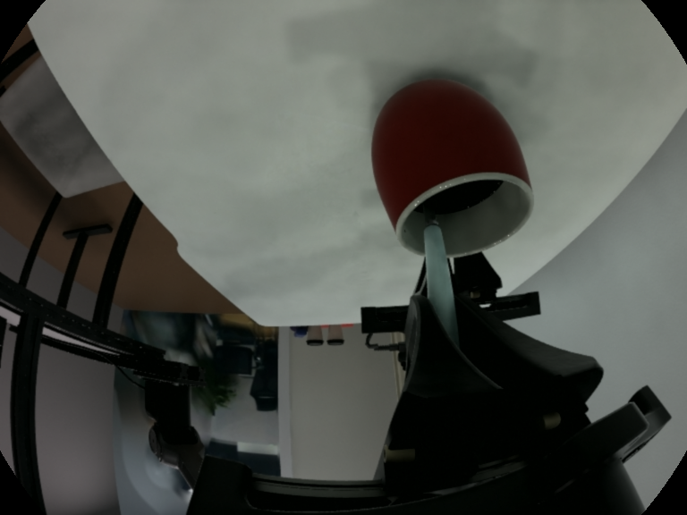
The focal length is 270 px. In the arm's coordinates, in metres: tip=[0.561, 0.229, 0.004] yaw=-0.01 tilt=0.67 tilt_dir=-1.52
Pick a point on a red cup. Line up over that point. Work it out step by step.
Red cup: pixel (483, 153)
Going straight down, the gripper lands at: (408, 185)
Offset right in the image: about 0.021 m
Offset up in the image: about 0.048 m
Image right, in the arm's axes = (cos(yaw), sin(yaw)) = (cos(-0.01), sin(-0.01)) = (1.000, -0.010)
Image up, in the arm's axes = (-sin(yaw), cos(yaw)) = (0.010, 1.000)
Move = offset right * image right + offset up * image up = 0.021 * (1.000, -0.010) + 0.048 * (0.010, 1.000) = (0.021, 0.048) m
New position = tip + move = (0.561, 0.229) + (0.021, 0.048) = (0.582, 0.277) m
Length of the move = sqrt(0.021^2 + 0.048^2) = 0.052 m
Already lined up (within 0.02 m)? 0.052 >= 0.02, so no
